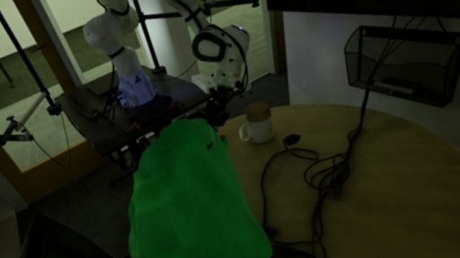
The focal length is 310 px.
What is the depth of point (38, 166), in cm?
241.1
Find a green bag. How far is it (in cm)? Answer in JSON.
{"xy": [182, 243], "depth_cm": 56.5}
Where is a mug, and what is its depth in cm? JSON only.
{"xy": [258, 125], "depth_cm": 104.3}
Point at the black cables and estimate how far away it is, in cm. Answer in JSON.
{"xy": [340, 186], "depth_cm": 81.1}
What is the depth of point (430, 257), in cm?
63.3
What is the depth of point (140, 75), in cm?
137.5
